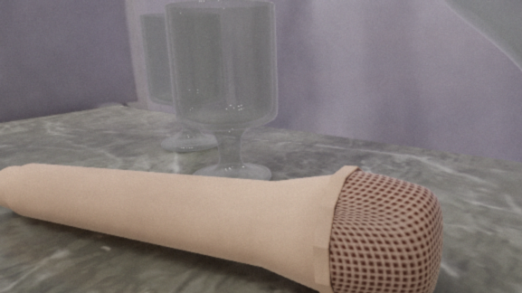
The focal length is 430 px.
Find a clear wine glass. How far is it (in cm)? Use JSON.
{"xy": [224, 84], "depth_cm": 24.6}
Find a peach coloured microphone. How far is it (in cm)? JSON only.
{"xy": [237, 208], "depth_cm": 15.9}
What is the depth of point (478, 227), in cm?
21.6
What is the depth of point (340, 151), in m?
0.36
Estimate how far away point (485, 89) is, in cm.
39.4
